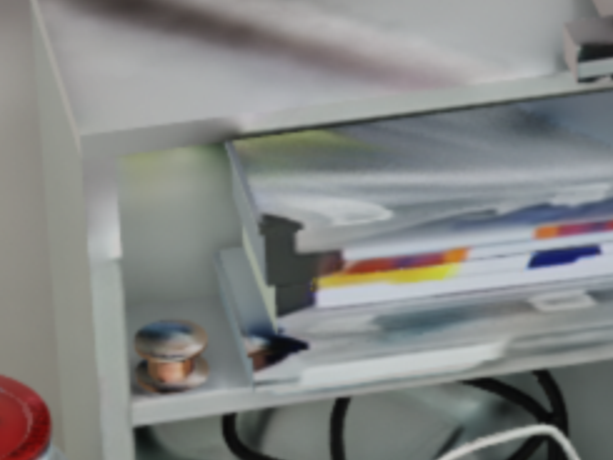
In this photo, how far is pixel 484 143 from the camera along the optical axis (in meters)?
2.490

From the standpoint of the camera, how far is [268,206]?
2.442m

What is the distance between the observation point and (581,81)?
240.2 cm

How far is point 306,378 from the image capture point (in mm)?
2476

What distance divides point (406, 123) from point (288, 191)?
94 millimetres

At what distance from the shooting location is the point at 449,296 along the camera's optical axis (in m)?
2.474

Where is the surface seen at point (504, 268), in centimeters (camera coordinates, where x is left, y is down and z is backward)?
(-10.7, 2.1, -247.2)

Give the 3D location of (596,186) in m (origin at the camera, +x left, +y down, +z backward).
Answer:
(-0.156, -0.024, -2.453)

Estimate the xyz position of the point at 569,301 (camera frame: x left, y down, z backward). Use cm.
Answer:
(-14.3, 3.9, -248.6)

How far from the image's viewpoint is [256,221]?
243.1 cm

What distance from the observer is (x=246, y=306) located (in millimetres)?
2492

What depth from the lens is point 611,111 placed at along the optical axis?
99.02 inches

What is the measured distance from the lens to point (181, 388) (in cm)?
247.6
